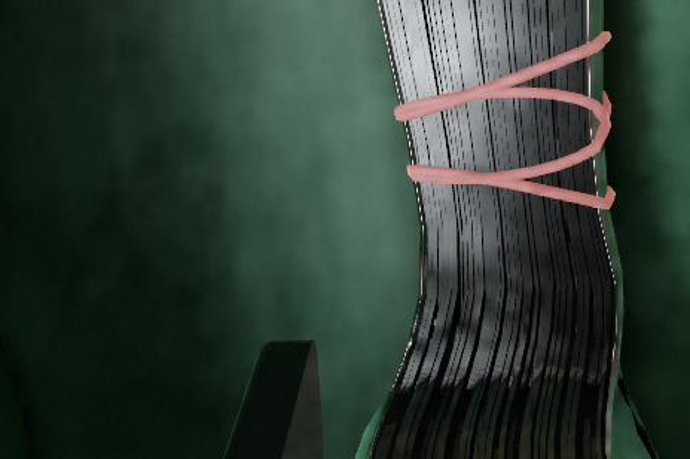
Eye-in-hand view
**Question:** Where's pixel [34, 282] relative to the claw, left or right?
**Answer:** left

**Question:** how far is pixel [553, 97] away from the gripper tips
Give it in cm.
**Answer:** 4.0

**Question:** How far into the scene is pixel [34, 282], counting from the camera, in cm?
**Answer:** 19.9

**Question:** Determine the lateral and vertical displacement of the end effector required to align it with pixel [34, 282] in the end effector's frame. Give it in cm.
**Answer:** 8.6 to the left, 1.6 down

